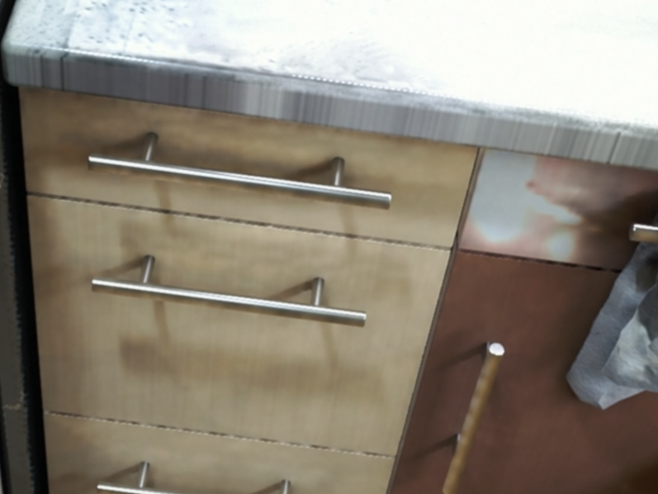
For the grey towel @ 651,312 and point 522,389, which is farther from the camera?
point 522,389

For point 395,471 and point 510,182, which is farther from the camera?
point 395,471

For point 215,429 and point 136,79, which is farther from the camera?
point 215,429

For point 166,83 and point 471,260, which is farther from the camera?
point 471,260

Determine the distance from the grey towel @ 651,312 to point 510,182. Report lengths in centimeters. Roughly is fine.
13 cm

Distance between point 471,260 and point 395,471 please
Report lengths in centimeters. Roughly is fine.
30 cm

